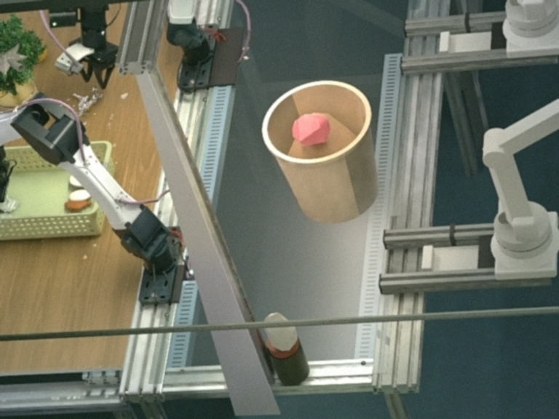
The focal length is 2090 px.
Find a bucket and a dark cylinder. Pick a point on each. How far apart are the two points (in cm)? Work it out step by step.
Bucket: at (338, 177), depth ~ 424.0 cm
Dark cylinder: at (288, 368), depth ~ 407.9 cm
Gap across the image ~ 38.7 cm
Depth gap = 424.0 - 407.9 = 16.1 cm
Straight-line distance = sqrt(gap across the image**2 + depth gap**2) = sqrt(38.7**2 + 16.1**2) = 41.9 cm
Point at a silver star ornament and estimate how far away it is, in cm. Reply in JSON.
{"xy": [9, 60], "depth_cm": 459.8}
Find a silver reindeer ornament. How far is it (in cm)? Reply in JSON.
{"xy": [84, 104], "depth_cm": 475.1}
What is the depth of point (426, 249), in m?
4.23
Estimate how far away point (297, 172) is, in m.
4.24
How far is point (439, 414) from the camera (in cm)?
493.2
